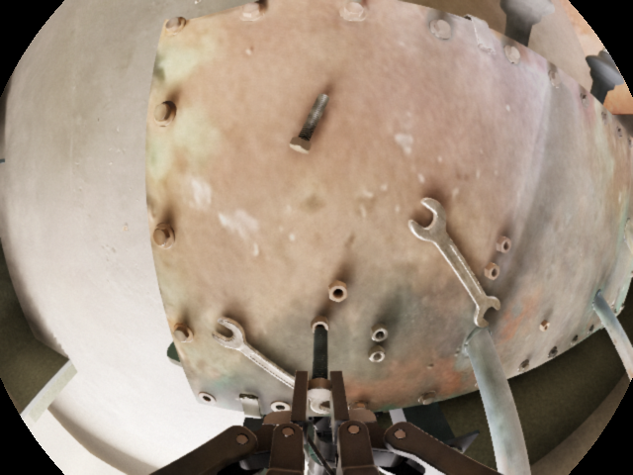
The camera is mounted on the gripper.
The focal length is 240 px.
Question: Tell me how far into the scene the grey clip at (251, 405) sits, measured from the camera. In inches, please. Reply in plain English.
Answer: Approximately 8.8 in.

Question: Quick one: how much further out is the grey metal structure at (498, 408) than the hex bolt at (316, 384) (inches)? Reply in plain English.
Answer: by 1.1 in

Question: Give me the depth of the wrench at (443, 243). In inches, please. Reply in plain English.
Answer: 7.0 in.

Question: Identify whichever of the spot at pixel (267, 38) and the spot at pixel (113, 220) lies farther from the camera. Reply in plain English.
Answer: It would be the spot at pixel (113, 220).

Question: What's the 3D distance the grey metal structure at (498, 408) to the wrench at (443, 243) (inches)? Reply in plain English.
Answer: Close to 6.8 in.

